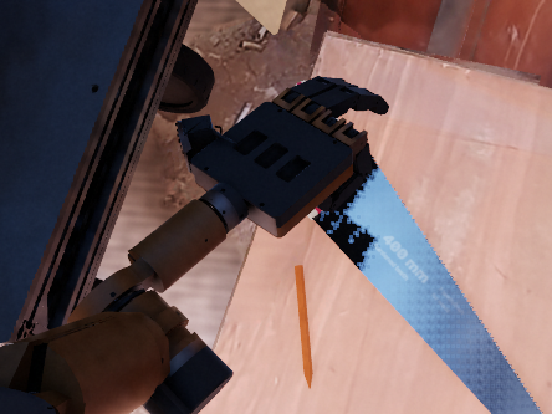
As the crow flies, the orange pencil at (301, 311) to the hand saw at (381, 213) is 15.7 cm.
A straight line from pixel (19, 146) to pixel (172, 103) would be 43.5 cm long.
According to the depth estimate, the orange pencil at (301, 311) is 103.4 cm from the camera.
